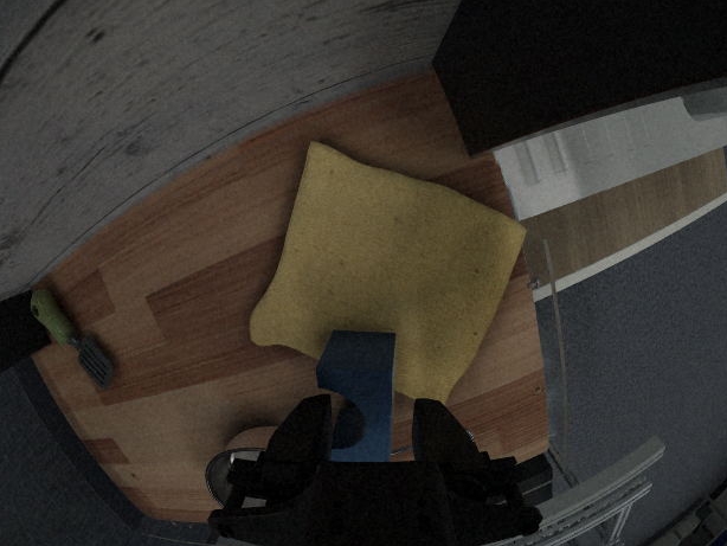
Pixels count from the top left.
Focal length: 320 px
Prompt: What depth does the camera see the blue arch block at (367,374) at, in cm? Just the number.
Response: 12

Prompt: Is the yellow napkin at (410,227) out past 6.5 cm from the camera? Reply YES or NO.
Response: YES

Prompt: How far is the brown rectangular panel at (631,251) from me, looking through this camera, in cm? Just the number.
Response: 26

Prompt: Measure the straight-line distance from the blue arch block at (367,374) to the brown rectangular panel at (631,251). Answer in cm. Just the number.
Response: 33

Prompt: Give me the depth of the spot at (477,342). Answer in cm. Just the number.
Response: 15

